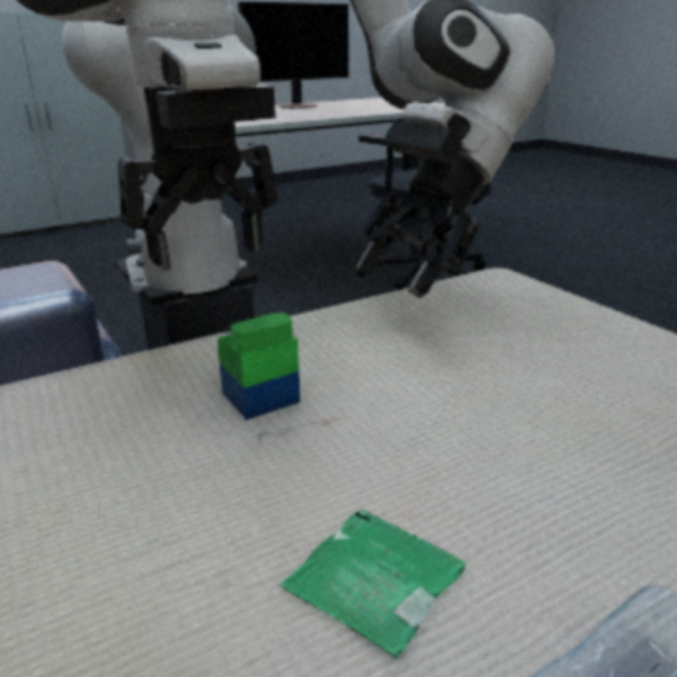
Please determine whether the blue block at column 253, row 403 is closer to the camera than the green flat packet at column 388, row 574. No.
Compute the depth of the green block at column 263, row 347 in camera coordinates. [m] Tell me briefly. That's 0.616 meters.
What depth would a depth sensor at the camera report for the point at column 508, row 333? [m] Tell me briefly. 0.809 meters or so.
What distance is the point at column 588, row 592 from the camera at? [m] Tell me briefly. Around 0.436 meters.
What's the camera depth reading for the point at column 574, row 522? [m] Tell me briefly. Maybe 0.498 meters.
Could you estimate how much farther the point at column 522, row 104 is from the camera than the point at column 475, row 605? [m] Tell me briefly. By about 0.268 meters.
